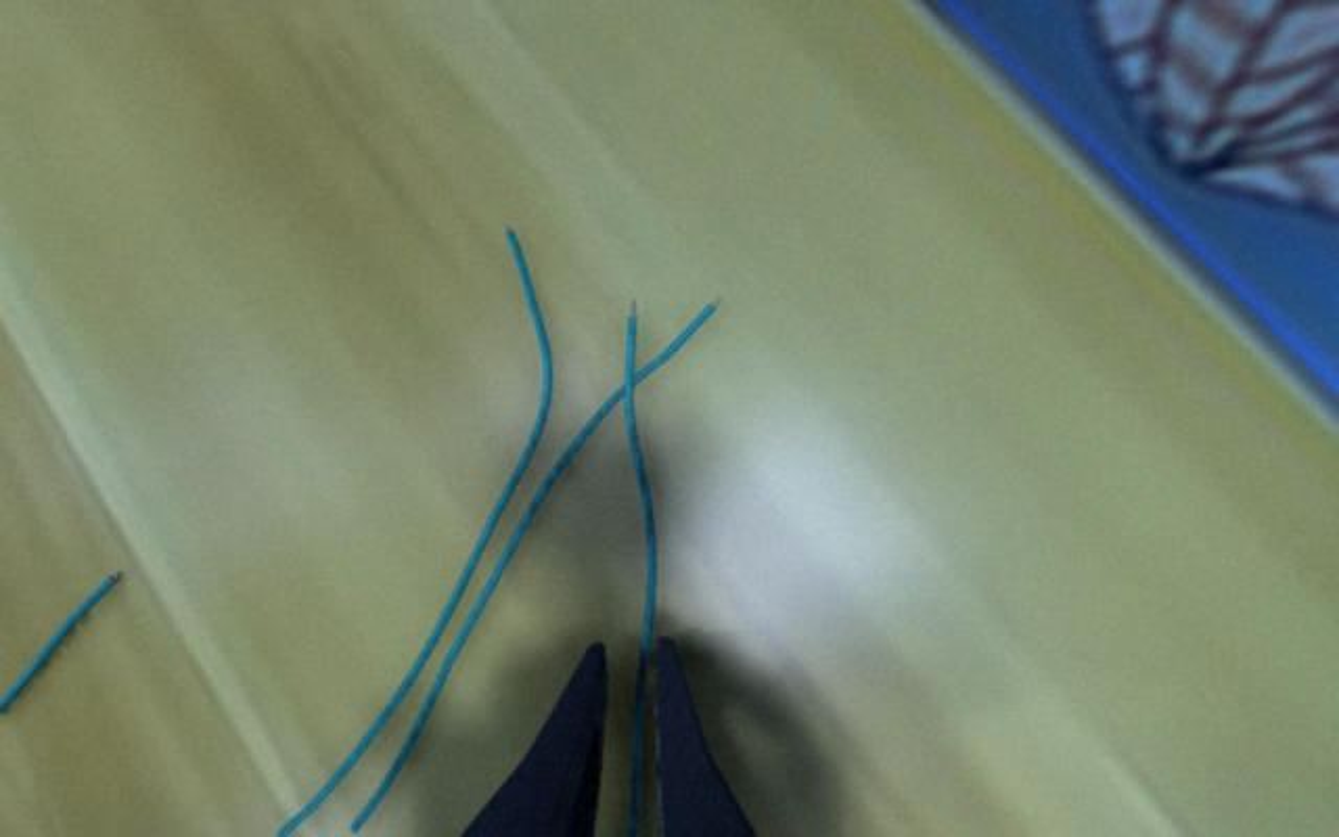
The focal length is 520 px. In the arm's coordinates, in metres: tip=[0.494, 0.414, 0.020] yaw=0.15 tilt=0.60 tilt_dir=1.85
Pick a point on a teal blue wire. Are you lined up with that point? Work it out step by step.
Teal blue wire: at (649, 522)
Spot straight below the gripper: (639, 642)
Gap right in the picture: about 0.003 m
Gap up in the picture: about 0.029 m
Picture right, in the arm's axes = (cos(yaw), sin(yaw)) = (cos(0.15), sin(0.15)) = (0.989, 0.149)
Picture up, in the arm's axes = (-sin(yaw), cos(yaw)) = (-0.149, 0.989)
Move = gap right * picture right + gap up * picture up = 0.003 * (0.989, 0.149) + 0.029 * (-0.149, 0.989) = (-0.001, 0.029) m
New position = tip + move = (0.494, 0.414) + (-0.001, 0.029) = (0.493, 0.443) m
Length of the move = sqrt((-0.001)^2 + 0.029^2) = 0.029 m
Lined up (within 0.02 m)? 0.029 >= 0.02, so no
